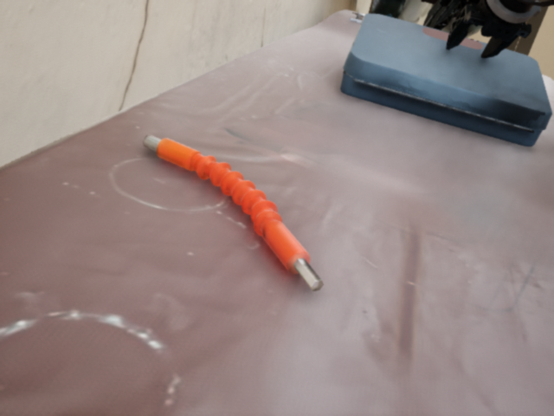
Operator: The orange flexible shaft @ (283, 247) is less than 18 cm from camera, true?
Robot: No.
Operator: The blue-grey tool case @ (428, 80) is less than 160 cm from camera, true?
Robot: Yes.
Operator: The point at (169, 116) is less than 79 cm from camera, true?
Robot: Yes.
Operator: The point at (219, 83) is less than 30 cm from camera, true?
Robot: No.
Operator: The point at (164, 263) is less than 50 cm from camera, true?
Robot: Yes.
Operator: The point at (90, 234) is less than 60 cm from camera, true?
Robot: Yes.
